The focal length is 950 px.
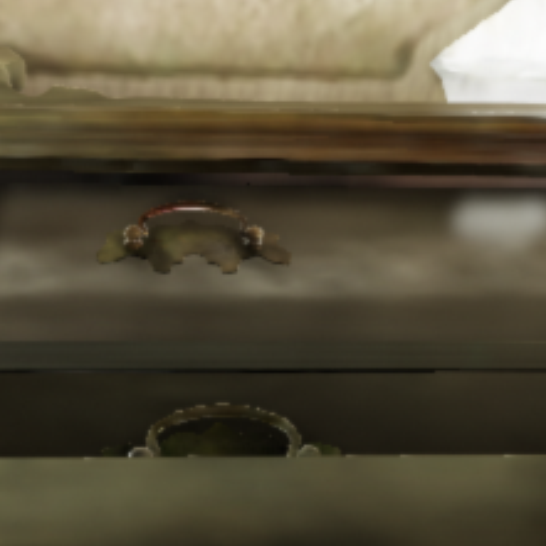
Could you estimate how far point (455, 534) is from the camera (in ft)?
0.63

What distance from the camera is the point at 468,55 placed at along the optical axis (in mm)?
654

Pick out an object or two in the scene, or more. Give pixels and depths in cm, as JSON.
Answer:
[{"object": "crumpled tissue", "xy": [532, 30], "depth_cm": 65.4}]

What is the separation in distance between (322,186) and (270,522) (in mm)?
392

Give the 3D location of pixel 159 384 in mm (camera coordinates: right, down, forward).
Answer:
(-47, 46, 388)

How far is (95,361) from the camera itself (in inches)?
15.54

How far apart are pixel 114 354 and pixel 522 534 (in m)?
0.24

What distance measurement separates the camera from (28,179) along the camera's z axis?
0.54 metres

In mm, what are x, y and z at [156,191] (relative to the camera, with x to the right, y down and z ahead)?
(-66, -46, 547)

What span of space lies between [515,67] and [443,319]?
0.27m

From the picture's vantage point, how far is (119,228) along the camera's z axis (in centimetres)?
50.7

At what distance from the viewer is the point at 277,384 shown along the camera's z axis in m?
0.40

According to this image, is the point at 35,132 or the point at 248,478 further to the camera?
the point at 35,132

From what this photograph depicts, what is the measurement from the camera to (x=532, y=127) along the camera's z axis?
23.64 inches

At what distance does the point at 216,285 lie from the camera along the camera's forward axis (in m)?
0.47

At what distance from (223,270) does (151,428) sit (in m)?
0.14

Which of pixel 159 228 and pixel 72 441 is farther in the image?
pixel 159 228

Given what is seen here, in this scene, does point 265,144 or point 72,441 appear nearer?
point 72,441
